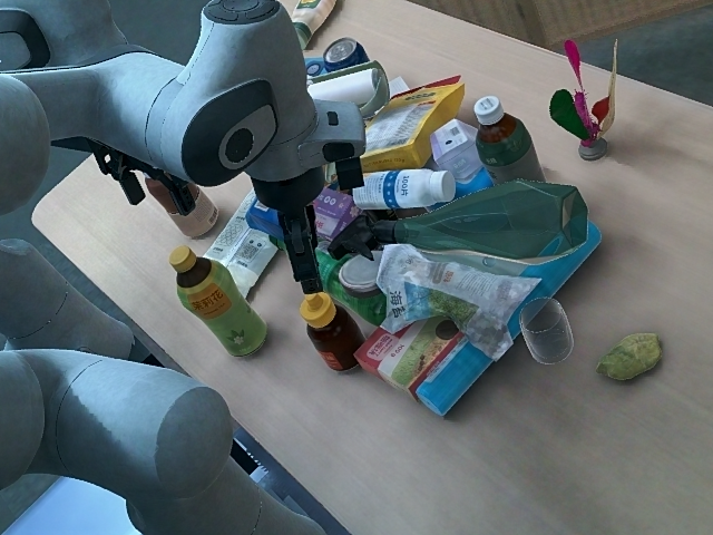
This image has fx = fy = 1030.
1. in the picture how much farther away the point at <354, 232> is than the dark green translucent bottle at <543, 221>
Approx. 174 mm
2. Find the depth of the point at <438, 192>.
Approx. 1272 mm
3. Could you work out the distance between the clear cup at <554, 346> and the dark green translucent bottle at <543, 221>?
Approx. 139 mm
4. Estimate the distance from the camera to the clear cup at <554, 346>.
Approx. 1140 mm
